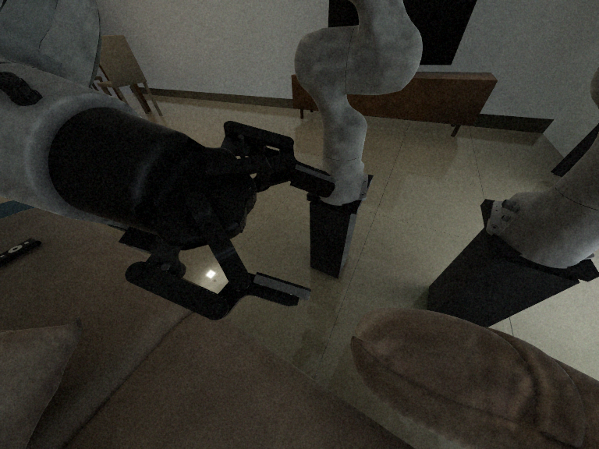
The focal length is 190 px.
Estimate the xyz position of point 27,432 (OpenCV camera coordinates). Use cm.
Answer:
(-32.8, 25.1, 22.9)

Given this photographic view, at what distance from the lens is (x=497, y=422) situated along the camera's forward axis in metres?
0.146

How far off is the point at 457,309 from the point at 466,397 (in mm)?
633

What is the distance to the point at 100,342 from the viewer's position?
34.6 cm

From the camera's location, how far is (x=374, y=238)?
3.360 ft

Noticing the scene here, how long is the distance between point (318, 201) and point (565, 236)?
535mm

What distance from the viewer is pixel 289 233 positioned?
3.533ft

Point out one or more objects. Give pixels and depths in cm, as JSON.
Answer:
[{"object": "remote control", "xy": [33, 244], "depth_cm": 51.8}]

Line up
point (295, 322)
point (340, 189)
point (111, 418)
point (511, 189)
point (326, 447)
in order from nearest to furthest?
point (326, 447)
point (111, 418)
point (340, 189)
point (295, 322)
point (511, 189)

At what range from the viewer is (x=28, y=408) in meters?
0.234

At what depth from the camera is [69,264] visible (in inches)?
18.83

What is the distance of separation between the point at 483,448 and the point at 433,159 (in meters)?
1.881

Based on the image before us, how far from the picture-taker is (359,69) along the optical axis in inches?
14.34

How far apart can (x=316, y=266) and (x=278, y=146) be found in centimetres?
77.2

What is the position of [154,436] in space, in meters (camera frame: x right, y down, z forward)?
(-0.212, 0.308, 0.277)

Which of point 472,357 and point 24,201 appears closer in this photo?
point 24,201

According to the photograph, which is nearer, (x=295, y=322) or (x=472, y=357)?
(x=472, y=357)

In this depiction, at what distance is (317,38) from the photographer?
372 millimetres
